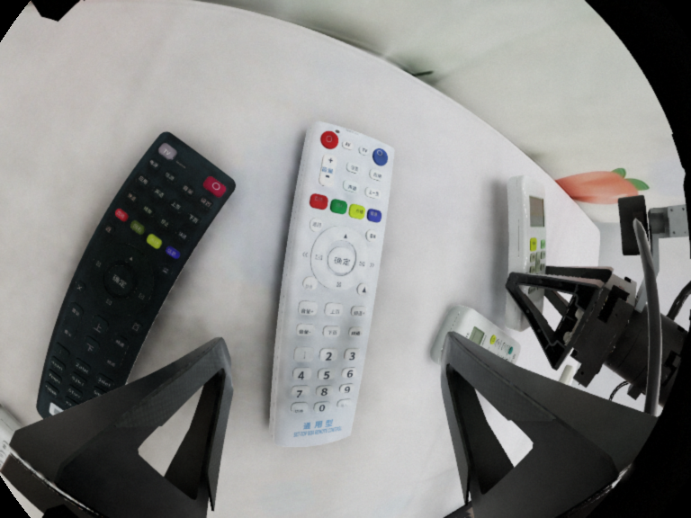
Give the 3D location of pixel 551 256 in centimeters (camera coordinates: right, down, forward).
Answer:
(27.4, -0.3, 30.3)

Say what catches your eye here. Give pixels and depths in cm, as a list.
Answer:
- long white remote [308,321]: 13.2 cm
- black remote [95,363]: 8.8 cm

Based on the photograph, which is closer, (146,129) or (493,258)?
(146,129)

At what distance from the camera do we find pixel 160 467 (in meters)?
0.116

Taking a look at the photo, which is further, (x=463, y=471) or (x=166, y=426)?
(x=166, y=426)

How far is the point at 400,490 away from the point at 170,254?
29.6cm

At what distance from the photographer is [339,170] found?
13.3cm

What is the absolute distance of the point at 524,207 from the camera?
0.185m

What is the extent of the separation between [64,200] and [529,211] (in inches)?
11.93

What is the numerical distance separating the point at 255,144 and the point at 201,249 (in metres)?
0.060

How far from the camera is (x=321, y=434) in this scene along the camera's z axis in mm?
141

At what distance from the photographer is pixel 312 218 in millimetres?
129

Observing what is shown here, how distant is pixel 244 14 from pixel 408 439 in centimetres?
33.8

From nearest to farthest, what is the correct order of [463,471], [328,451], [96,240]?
1. [463,471]
2. [96,240]
3. [328,451]

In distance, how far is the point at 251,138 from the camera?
131 mm

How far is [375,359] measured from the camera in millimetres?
180

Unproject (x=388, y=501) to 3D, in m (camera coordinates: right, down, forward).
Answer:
(0.044, 0.249, 0.211)

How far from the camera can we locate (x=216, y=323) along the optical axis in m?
0.132
